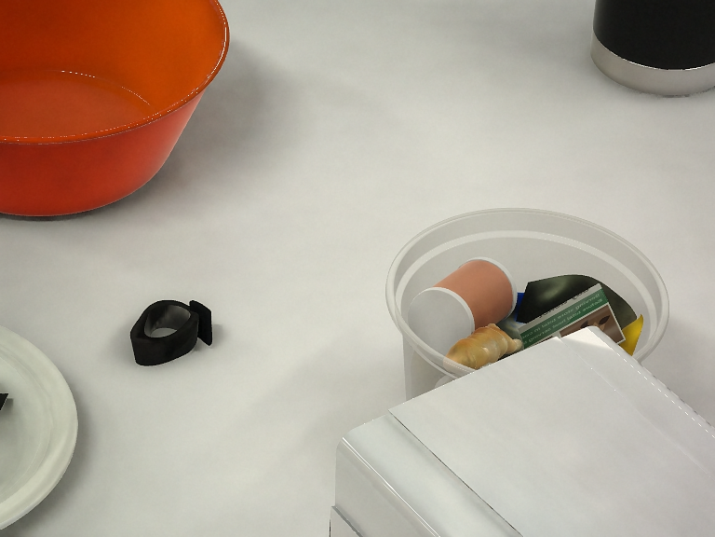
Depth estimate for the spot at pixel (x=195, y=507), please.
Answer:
Approx. 39.4 inches
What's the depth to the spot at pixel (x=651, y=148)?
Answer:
Approx. 47.8 inches
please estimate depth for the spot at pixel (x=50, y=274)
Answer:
Approx. 43.9 inches
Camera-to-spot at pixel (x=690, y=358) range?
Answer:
Approx. 42.9 inches
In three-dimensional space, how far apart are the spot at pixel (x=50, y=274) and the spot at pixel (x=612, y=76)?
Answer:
Approx. 12.5 inches
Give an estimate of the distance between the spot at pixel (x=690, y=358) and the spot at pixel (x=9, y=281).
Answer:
Approx. 12.0 inches
